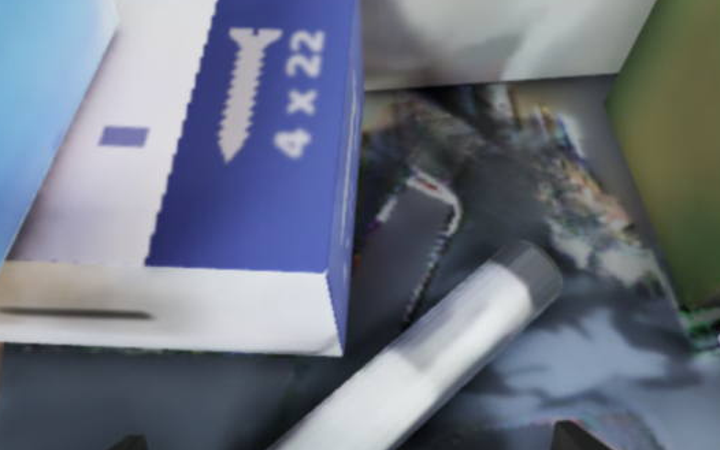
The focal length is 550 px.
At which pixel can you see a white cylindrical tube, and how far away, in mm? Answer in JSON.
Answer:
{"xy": [420, 352], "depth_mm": 117}

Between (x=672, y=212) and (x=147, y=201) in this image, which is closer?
(x=147, y=201)

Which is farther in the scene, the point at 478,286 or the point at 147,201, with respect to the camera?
the point at 478,286

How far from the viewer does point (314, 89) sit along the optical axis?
109 mm

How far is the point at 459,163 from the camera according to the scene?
16.1 cm

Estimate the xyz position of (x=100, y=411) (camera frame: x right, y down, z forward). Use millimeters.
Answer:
(-60, 43, 131)

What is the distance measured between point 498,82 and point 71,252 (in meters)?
0.133

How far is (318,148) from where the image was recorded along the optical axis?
0.336ft

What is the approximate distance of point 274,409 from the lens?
0.130m

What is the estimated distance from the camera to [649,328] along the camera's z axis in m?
0.136

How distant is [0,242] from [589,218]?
135mm

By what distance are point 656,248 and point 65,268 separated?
0.456ft

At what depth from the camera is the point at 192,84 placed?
111 millimetres

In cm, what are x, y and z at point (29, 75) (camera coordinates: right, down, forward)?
(-5.1, -2.3, 8.8)

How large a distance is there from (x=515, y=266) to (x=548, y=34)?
0.244 feet

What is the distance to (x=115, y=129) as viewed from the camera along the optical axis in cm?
10.6

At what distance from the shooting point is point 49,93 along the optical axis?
95 millimetres

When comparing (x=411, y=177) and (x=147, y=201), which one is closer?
(x=147, y=201)
